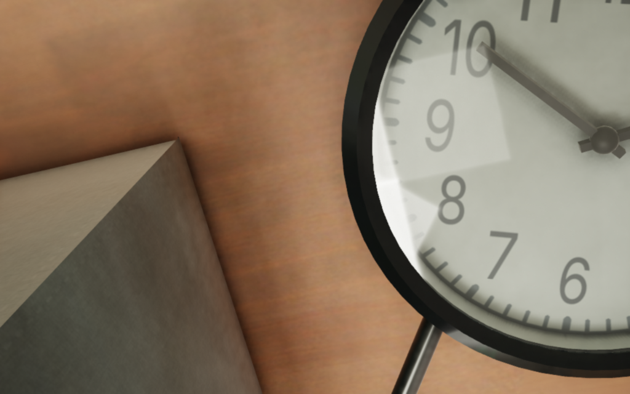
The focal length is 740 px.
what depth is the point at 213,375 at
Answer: 7.5in.
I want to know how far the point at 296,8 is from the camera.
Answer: 7.0in.
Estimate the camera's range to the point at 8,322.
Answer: 4.5in.
